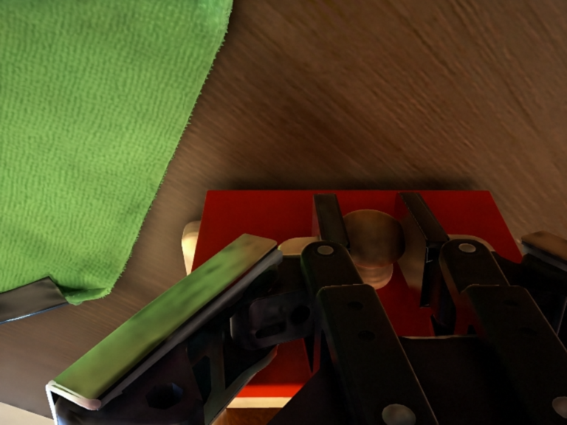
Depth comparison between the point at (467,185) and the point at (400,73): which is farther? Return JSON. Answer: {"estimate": "point at (467,185)"}
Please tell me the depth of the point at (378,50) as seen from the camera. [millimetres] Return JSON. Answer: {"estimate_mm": 180}
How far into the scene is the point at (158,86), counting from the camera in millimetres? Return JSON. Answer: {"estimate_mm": 187}
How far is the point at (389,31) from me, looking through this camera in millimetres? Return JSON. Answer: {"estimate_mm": 175}
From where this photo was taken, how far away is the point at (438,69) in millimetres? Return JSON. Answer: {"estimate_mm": 185}
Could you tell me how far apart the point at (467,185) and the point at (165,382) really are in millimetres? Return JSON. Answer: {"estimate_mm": 172}
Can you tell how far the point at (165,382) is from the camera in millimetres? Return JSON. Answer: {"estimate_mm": 86}
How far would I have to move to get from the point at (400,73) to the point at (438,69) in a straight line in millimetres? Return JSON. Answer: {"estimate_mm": 14}
